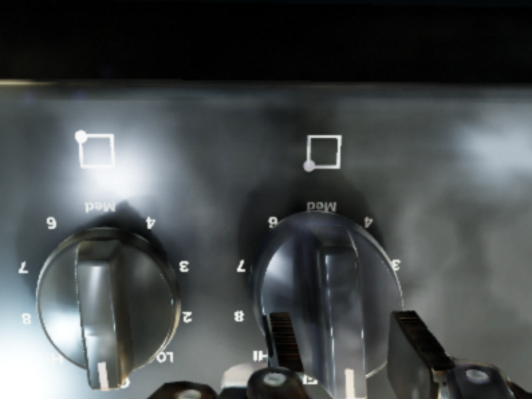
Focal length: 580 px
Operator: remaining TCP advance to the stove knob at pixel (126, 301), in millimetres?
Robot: 17 millimetres
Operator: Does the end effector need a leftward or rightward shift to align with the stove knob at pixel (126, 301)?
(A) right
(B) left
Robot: (B) left
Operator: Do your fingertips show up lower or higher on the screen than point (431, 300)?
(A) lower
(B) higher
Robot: (A) lower
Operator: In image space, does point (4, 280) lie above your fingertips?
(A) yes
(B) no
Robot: (A) yes
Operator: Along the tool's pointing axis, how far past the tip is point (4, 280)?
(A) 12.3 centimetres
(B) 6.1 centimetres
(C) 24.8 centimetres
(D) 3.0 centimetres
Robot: (D) 3.0 centimetres
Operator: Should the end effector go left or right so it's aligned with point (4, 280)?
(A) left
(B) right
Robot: (A) left
